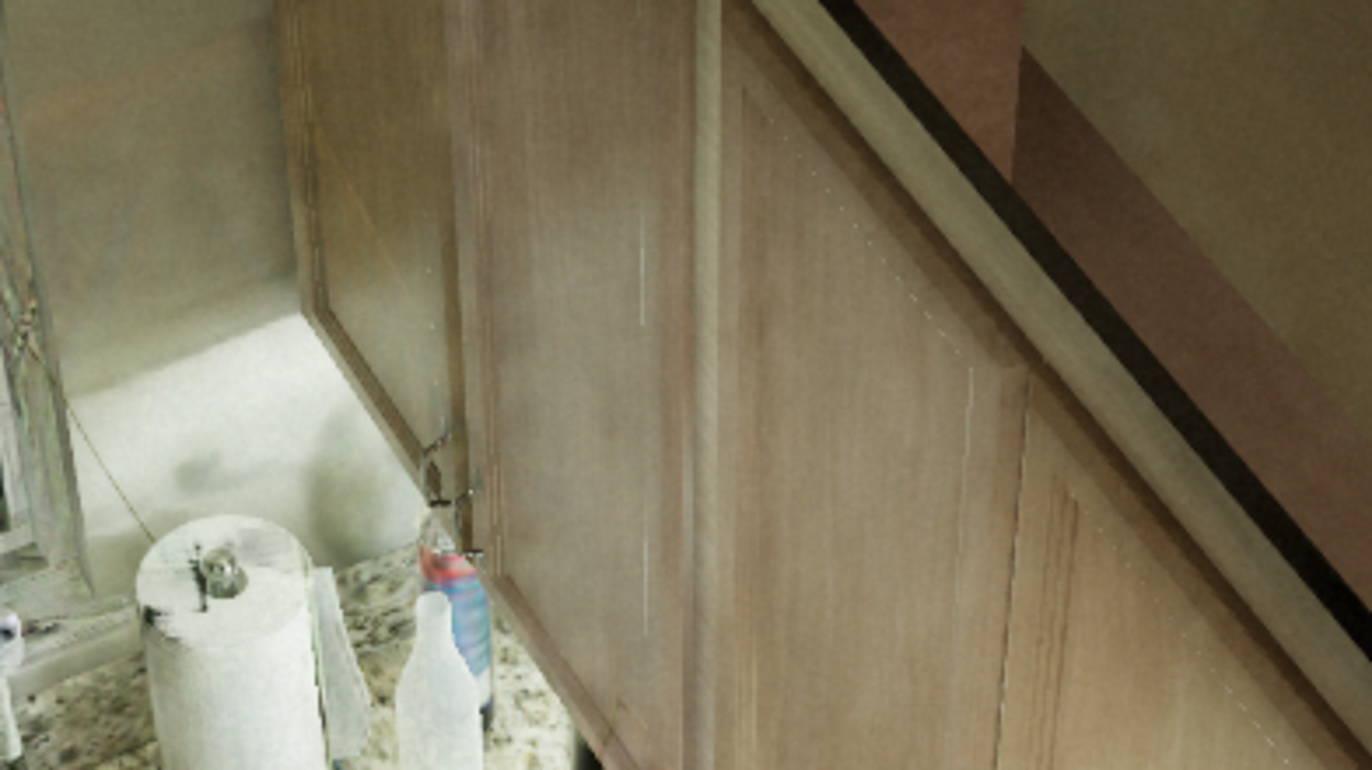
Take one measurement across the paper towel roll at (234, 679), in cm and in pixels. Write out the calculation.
Real size ≈ 19.4 cm
Opposite edges: (151, 692), (356, 662)
Apparent size = √((356 − 151)² + (692 − 662)²) = 207 px
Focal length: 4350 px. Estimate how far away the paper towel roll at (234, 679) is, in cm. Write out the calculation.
Distance = focal length × real size ÷ apparent size = 4350 × 19.4 ÷ 207 = 407.7 cm
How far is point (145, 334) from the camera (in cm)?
375.3
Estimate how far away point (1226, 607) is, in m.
2.29
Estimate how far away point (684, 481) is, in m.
3.03
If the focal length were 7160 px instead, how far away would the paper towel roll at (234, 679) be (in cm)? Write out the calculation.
Distance = focal length × real size ÷ apparent size = 7160 × 19.4 ÷ 207 = 671.0 cm
